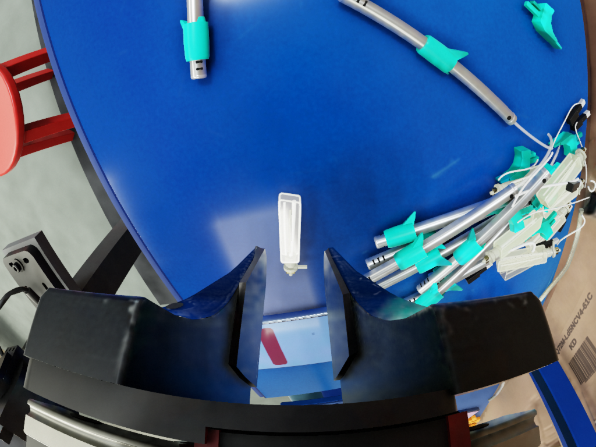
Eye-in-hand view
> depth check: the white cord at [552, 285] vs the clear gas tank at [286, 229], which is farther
The white cord
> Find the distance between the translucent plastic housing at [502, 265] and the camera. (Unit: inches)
Roughly 8.0 inches
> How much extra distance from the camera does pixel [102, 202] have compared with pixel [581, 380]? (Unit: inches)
Roughly 31.7 inches
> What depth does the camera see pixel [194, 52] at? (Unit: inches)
Roughly 4.8 inches
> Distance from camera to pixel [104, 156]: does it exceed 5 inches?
Yes
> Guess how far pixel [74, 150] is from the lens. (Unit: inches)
Roughly 34.4 inches
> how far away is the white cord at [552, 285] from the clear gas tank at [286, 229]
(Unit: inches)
Roughly 12.1 inches
